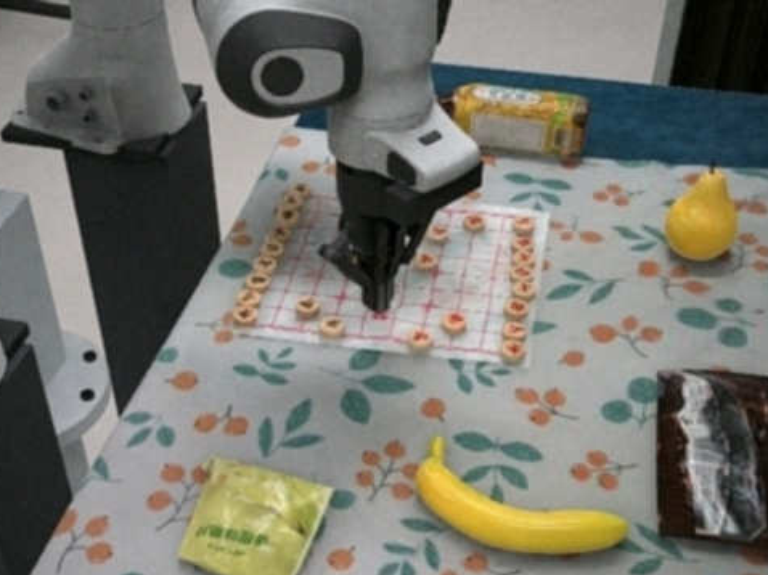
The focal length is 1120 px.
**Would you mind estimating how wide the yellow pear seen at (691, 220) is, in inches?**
3.0

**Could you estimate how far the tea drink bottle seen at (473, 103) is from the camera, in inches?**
51.9

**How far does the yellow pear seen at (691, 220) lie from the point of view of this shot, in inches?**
45.1

